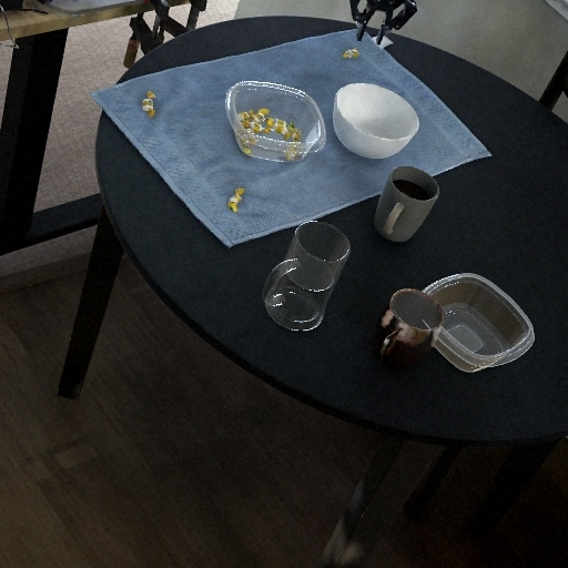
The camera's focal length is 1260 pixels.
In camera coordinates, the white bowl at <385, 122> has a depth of 2.34m.
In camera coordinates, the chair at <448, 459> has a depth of 2.56m.
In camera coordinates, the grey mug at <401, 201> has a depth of 2.08m.
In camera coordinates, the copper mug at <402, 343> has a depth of 1.88m.
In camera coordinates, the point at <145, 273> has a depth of 1.93m.
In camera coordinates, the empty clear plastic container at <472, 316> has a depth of 2.07m.
